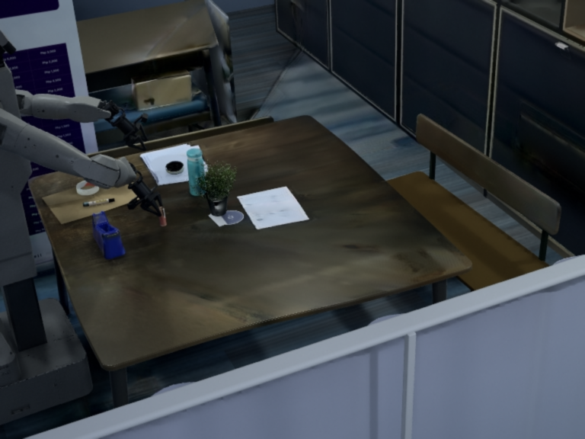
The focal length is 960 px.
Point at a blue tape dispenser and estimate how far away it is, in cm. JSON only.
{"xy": [107, 232], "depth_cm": 380.5}
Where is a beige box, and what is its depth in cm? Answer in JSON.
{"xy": [145, 89], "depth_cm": 541.4}
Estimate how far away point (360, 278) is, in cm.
353.2
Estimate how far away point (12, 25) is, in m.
4.293
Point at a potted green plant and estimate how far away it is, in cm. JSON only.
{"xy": [215, 197], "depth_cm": 384.4}
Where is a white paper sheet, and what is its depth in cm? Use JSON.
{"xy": [260, 204], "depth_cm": 399.3}
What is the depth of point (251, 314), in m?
3.373
